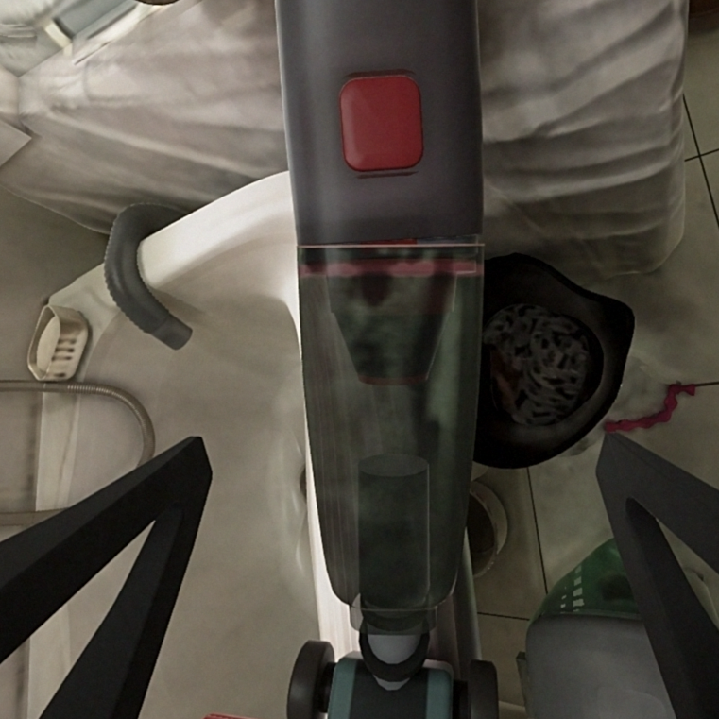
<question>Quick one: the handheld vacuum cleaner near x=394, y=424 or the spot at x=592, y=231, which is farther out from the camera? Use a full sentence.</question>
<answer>Of the spot at x=592, y=231 and the handheld vacuum cleaner near x=394, y=424, the one farther from the camera is the spot at x=592, y=231.</answer>
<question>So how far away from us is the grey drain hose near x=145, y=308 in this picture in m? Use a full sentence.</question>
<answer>From where the picture was taken, the grey drain hose near x=145, y=308 is about 0.451 m away.</answer>
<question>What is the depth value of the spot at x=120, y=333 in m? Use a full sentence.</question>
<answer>The camera is separated from the spot at x=120, y=333 by 0.527 m.</answer>
